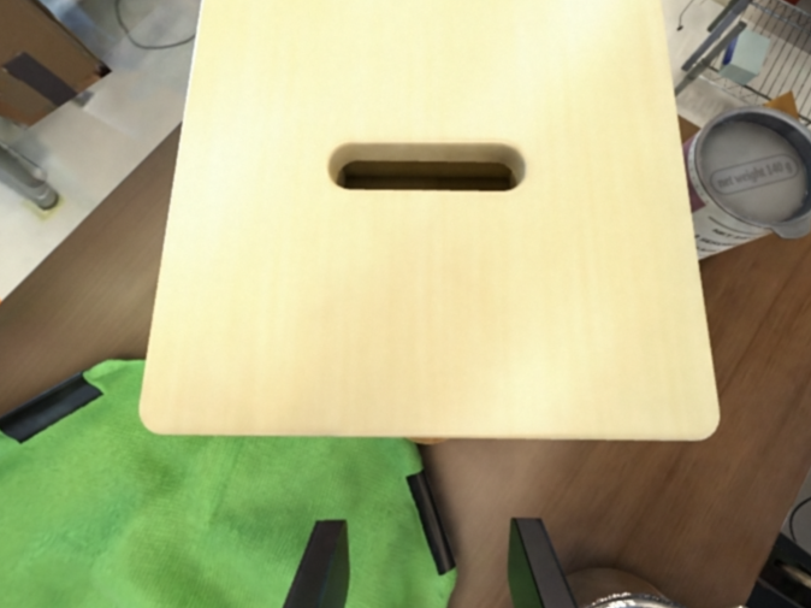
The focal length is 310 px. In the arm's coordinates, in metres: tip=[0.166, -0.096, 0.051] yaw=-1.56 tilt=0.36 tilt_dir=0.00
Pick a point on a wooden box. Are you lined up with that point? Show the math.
Wooden box: pixel (431, 291)
Where the gripper would land: (425, 443)
Gap right in the picture: about 0.001 m
Gap up in the picture: about 0.066 m
Picture right, in the arm's axes = (cos(yaw), sin(yaw)) = (cos(-1.56), sin(-1.56)) = (0.011, -1.000)
Picture up, in the arm's axes = (-sin(yaw), cos(yaw)) = (1.000, 0.011)
Move = gap right * picture right + gap up * picture up = 0.001 * (0.011, -1.000) + 0.066 * (1.000, 0.011) = (0.066, 0.000) m
New position = tip + move = (0.166, -0.096) + (0.066, 0.000) = (0.232, -0.096) m
Length of the move = sqrt(0.066^2 + 0.000^2) = 0.066 m
Lined up (within 0.02 m)? 0.066 >= 0.02, so no
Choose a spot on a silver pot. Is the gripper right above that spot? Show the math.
Silver pot: pixel (587, 595)
Where the gripper would land: (425, 443)
Gap right in the picture: about 0.077 m
Gap up in the picture: about -0.064 m
Picture right, in the arm's axes = (cos(yaw), sin(yaw)) = (cos(-1.56), sin(-1.56)) = (0.011, -1.000)
Picture up, in the arm's axes = (-sin(yaw), cos(yaw)) = (1.000, 0.011)
Move = gap right * picture right + gap up * picture up = 0.077 * (0.011, -1.000) + (-0.064) * (1.000, 0.011) = (-0.063, -0.078) m
New position = tip + move = (0.166, -0.096) + (-0.063, -0.078) = (0.103, -0.174) m
Length of the move = sqrt((-0.063)^2 + (-0.078)^2) = 0.100 m
Lined up (within 0.02 m)? 0.100 >= 0.02, so no
